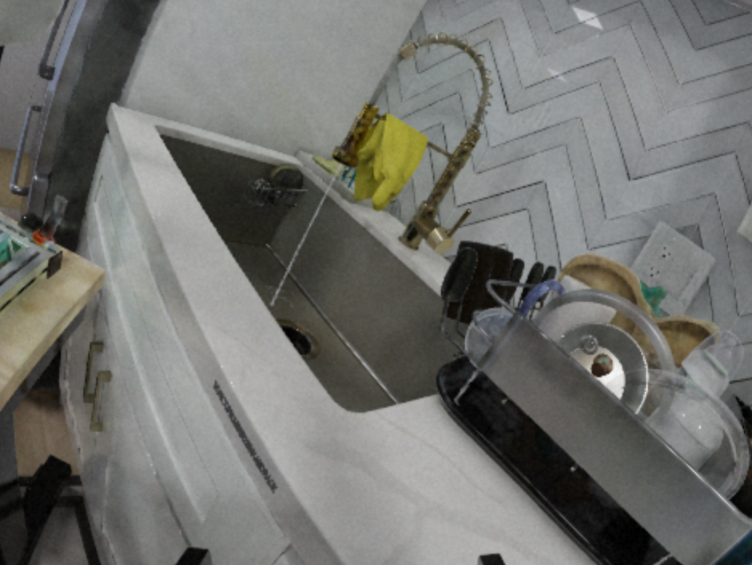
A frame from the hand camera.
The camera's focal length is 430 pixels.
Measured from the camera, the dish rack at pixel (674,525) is nine inches away.
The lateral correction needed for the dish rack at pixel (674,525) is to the right.
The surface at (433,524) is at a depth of eleven inches.
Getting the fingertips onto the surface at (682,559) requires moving ten inches right, five inches down and four inches forward.
